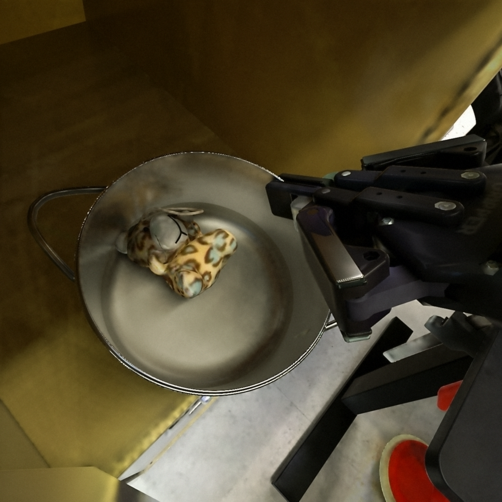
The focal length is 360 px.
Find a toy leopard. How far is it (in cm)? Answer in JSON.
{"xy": [175, 235], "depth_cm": 20.4}
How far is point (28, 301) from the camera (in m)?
0.243
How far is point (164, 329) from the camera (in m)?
0.217
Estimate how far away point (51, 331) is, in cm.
23.7
